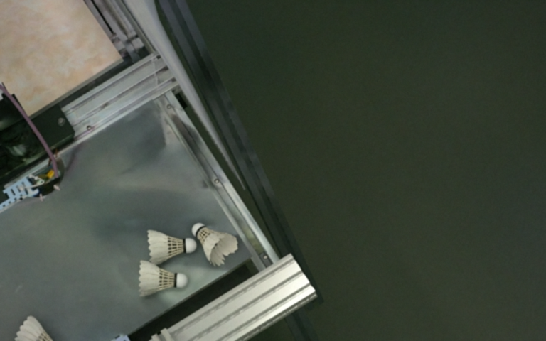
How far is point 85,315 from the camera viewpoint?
3.921 m

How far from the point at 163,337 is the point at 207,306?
100mm

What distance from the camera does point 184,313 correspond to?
394.7 cm

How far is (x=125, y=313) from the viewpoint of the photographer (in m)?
3.907

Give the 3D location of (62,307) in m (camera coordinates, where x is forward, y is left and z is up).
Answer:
(3.937, 0.387, -0.251)

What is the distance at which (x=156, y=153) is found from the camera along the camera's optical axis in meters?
4.032

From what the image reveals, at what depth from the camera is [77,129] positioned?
4092 mm

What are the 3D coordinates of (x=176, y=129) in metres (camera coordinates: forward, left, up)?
(4.052, 0.182, 0.077)

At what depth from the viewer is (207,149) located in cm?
402.2

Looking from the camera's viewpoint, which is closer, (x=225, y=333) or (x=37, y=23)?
(x=225, y=333)

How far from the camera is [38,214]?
158.52 inches

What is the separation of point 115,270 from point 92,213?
0.128 metres

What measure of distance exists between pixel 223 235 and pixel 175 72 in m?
0.313

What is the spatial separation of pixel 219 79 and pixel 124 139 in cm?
39.8

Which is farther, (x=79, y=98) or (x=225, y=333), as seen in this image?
(x=79, y=98)

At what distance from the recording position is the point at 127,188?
4013 millimetres

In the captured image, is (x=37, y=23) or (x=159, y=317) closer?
(x=159, y=317)
